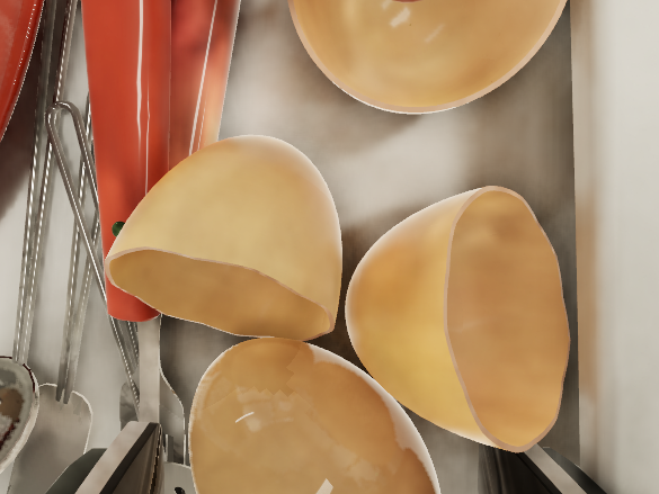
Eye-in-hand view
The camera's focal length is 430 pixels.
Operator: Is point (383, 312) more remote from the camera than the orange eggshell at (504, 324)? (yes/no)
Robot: no
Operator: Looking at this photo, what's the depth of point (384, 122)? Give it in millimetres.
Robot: approx. 102 millimetres
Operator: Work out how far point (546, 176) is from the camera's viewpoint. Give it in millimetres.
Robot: approx. 101 millimetres
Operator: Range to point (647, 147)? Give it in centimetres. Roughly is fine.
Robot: approx. 7 centimetres
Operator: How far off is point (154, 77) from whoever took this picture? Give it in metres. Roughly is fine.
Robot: approx. 0.08 metres
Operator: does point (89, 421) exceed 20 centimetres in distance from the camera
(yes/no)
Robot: no
